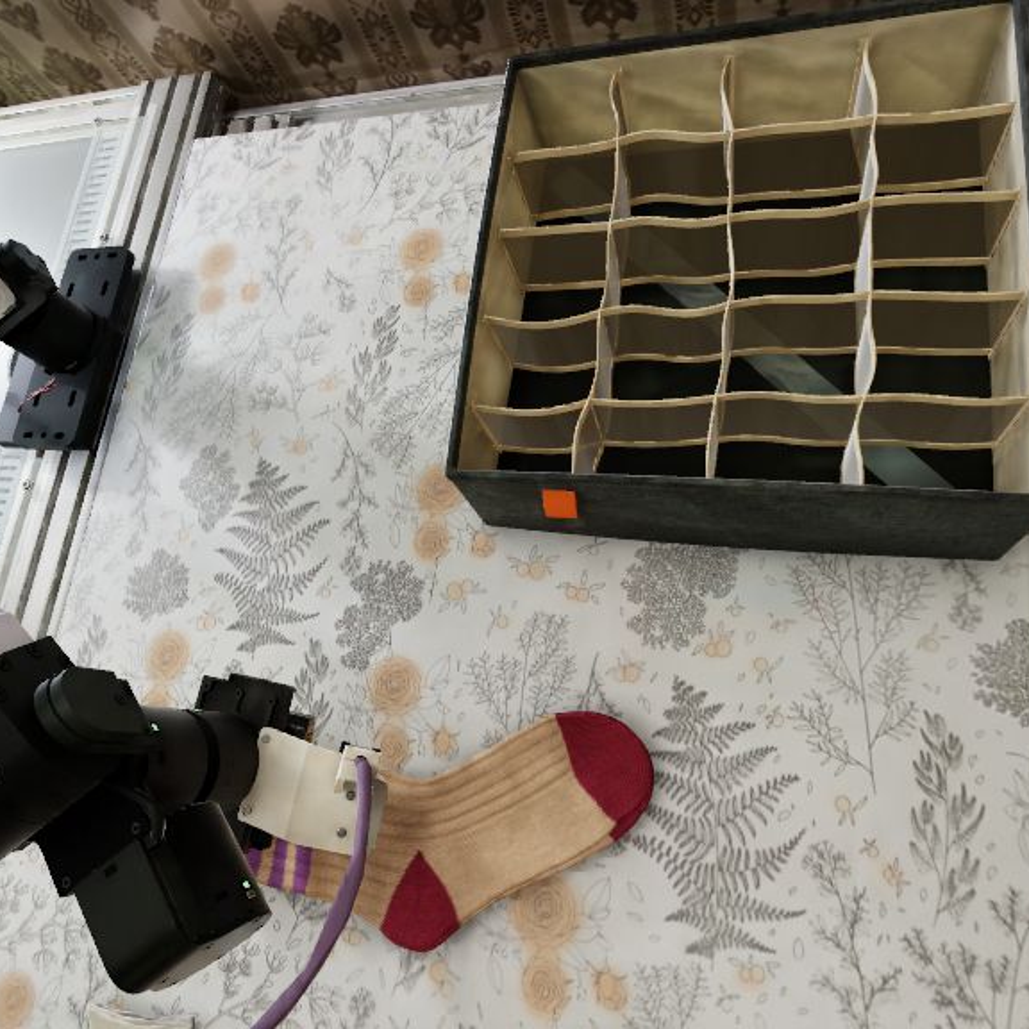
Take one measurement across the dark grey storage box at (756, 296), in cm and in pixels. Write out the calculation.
Real size ≈ 34.5 cm
Edge pixels: (756, 20), (756, 549)
Apparent size = 549 - 20 = 529 px
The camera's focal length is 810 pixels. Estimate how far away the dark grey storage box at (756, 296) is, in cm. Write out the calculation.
Distance = focal length × real size / apparent size = 810 × 34.5 / 529 = 52.8 cm
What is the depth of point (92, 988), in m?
0.569
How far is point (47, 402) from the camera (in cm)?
71.8
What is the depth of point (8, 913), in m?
0.607
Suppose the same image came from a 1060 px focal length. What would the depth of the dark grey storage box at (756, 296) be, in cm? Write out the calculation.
Distance = focal length × real size / apparent size = 1060 × 34.5 / 529 = 69.1 cm
